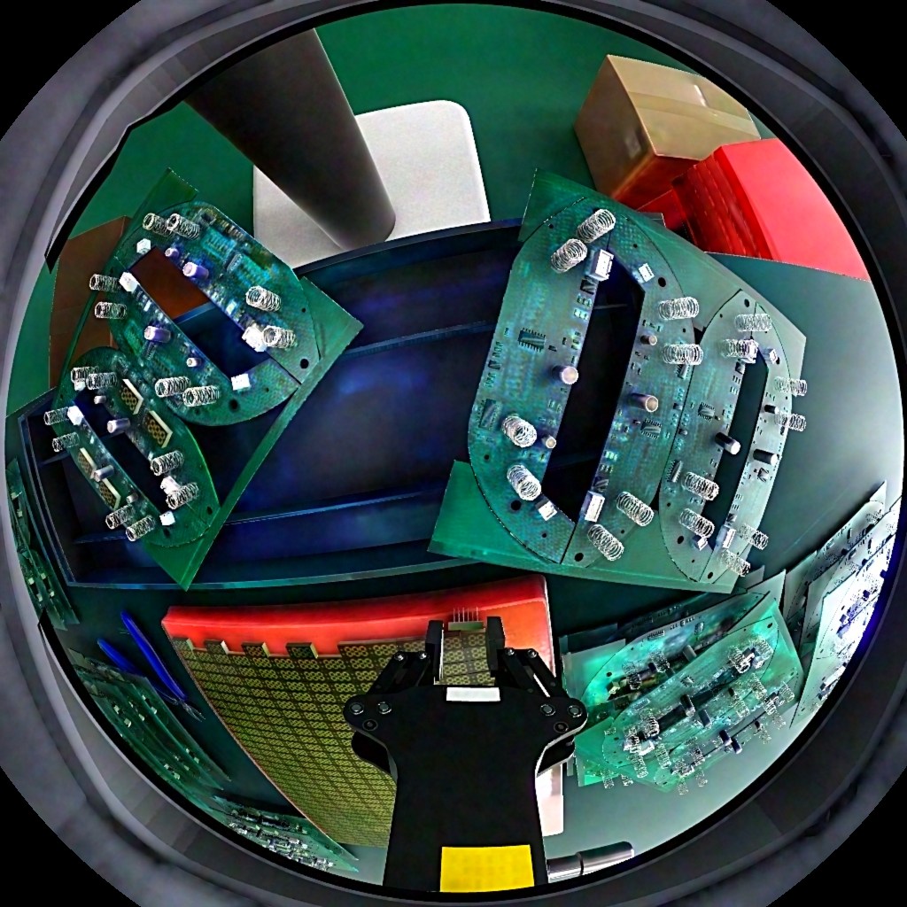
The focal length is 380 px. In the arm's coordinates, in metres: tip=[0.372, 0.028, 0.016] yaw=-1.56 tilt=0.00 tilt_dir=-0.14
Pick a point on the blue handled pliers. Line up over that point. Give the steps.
Blue handled pliers: pixel (114, 656)
Going straight down, the gripper lands at: (464, 624)
Error right in the image ≈ -0.365 m
Error up in the image ≈ -0.134 m
Image right, in the arm's axes = (cos(yaw), sin(yaw)) = (cos(-1.56), sin(-1.56)) = (0.011, -1.000)
Image up, in the arm's axes = (-sin(yaw), cos(yaw)) = (1.000, 0.011)
Move = error right × image right + error up × image up = -0.365 × (0.011, -1.000) + (-0.134) × (1.000, 0.011) = (-0.138, 0.364) m
Target = tip + move = (0.372, 0.028) + (-0.138, 0.364) = (0.234, 0.392) m
Length of the move = √((-0.138)² + 0.364²) = 0.389 m
Lined up to begin with (within 0.02 m)? 0.389 ≥ 0.02, so no
